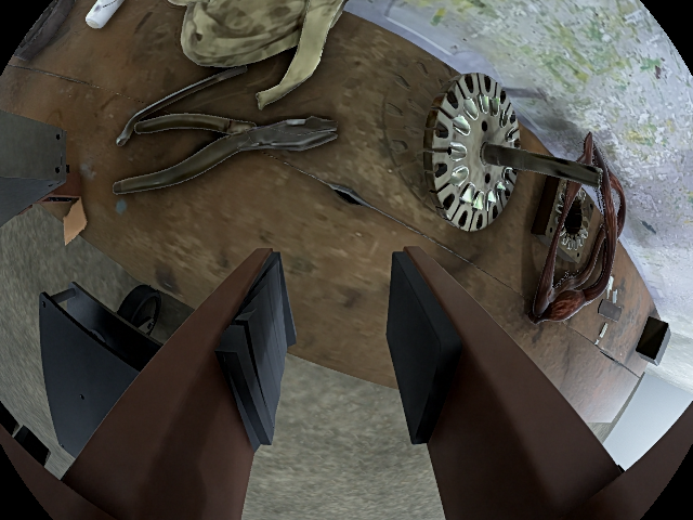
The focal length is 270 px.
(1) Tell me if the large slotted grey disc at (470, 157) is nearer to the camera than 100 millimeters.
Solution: No
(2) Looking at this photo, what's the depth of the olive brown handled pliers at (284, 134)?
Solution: Roughly 197 millimeters
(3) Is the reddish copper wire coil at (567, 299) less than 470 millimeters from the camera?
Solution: Yes
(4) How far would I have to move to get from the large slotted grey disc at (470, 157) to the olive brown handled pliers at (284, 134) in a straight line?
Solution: Roughly 149 millimeters
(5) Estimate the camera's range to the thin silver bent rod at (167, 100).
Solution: Roughly 180 millimeters
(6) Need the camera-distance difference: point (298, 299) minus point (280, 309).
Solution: Roughly 171 millimeters
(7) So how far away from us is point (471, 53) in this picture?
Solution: Roughly 247 millimeters
